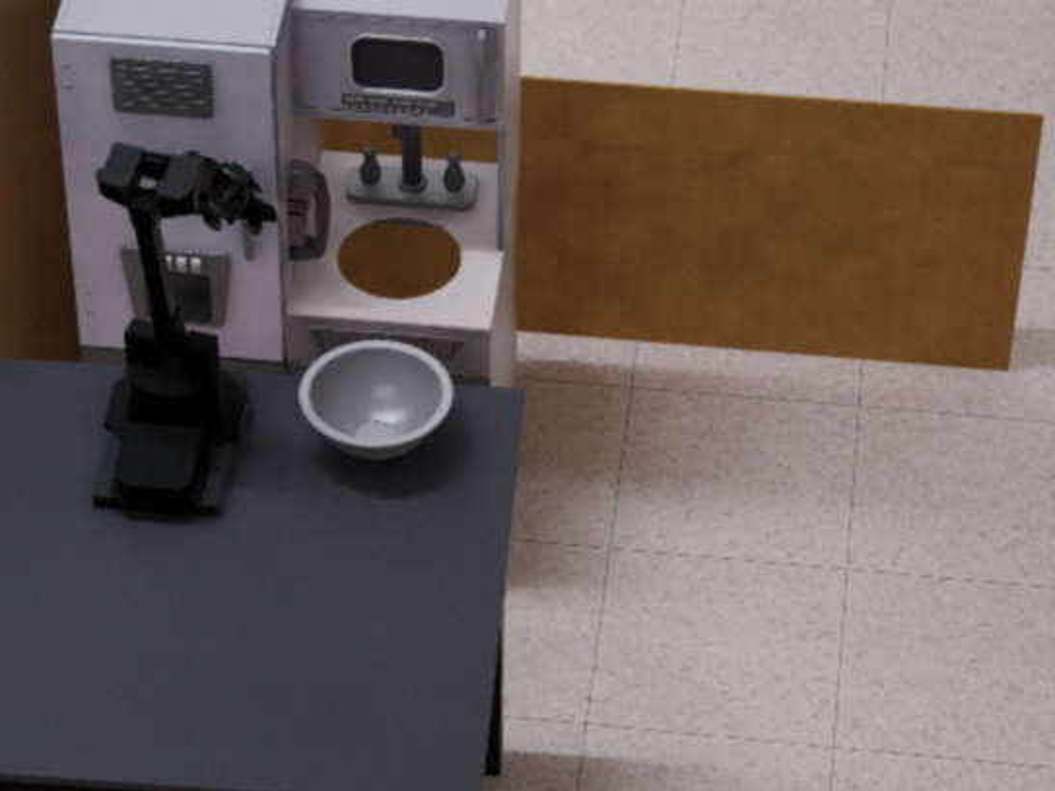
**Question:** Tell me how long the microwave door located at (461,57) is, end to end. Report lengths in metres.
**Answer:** About 0.24 metres

